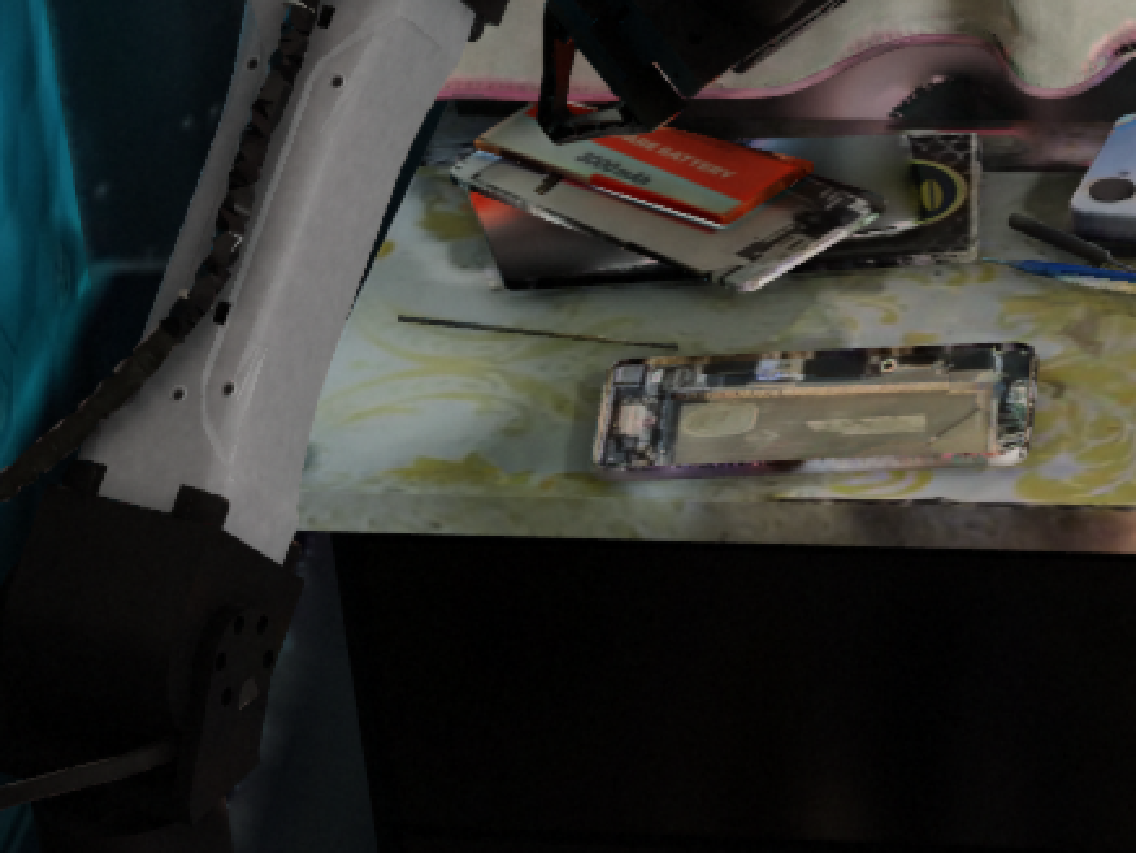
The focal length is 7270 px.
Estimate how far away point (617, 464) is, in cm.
259.7
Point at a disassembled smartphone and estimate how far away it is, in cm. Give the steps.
Location: (957, 409)
Opposite edges: (597, 420), (1034, 403)
Size in the image = √((1034 − 597)² + (420 − 403)²) = 437 px
Real size ≈ 15.7 cm
Depth = focal length × real size ÷ size in the image = 7270 × 15.7 ÷ 437 = 261.2 cm
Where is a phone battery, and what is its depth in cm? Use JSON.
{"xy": [687, 185], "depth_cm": 274.1}
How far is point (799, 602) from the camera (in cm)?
259.9
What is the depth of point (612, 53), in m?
2.657
